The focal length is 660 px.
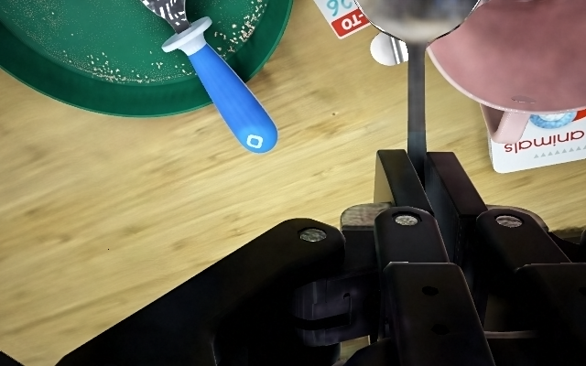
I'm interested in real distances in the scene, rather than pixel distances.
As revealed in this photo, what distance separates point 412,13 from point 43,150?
0.331 meters

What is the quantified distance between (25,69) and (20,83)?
31mm

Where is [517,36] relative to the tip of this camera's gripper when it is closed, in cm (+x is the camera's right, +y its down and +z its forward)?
(8.5, -7.6, 17.0)

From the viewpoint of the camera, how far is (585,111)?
39.7cm

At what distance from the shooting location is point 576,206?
475 millimetres

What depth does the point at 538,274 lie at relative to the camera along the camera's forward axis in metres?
0.100

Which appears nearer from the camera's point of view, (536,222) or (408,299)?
(408,299)

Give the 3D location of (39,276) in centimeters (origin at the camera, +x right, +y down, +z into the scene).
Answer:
(-20.8, 7.7, 54.4)

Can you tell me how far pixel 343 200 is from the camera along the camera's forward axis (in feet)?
1.558

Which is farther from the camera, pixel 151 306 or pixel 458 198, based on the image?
pixel 458 198

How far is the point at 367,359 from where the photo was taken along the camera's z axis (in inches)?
3.63

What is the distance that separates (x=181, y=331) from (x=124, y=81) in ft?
1.067

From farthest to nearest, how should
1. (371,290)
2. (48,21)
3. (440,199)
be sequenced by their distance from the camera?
(48,21) → (440,199) → (371,290)

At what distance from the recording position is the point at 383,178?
0.156 meters

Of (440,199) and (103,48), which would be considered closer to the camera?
(440,199)

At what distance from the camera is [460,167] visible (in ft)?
0.511

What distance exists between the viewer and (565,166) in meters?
0.448

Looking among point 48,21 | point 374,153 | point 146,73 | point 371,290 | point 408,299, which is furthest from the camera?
point 374,153

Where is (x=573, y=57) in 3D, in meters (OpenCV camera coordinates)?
(0.137, -0.062, 0.323)

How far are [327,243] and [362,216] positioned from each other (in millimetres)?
23

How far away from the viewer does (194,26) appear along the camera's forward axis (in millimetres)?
345

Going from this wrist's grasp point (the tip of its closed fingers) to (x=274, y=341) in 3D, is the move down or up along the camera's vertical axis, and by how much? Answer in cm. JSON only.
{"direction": "down", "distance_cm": 2.9}

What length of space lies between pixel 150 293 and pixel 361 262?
463 mm

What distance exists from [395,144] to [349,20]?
9.9cm

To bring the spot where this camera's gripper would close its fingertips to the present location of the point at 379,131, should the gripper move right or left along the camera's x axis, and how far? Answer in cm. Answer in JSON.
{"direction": "right", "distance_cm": 2.5}

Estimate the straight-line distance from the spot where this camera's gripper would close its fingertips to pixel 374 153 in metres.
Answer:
0.273

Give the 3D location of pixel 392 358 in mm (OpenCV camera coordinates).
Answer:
(14, 24, 92)
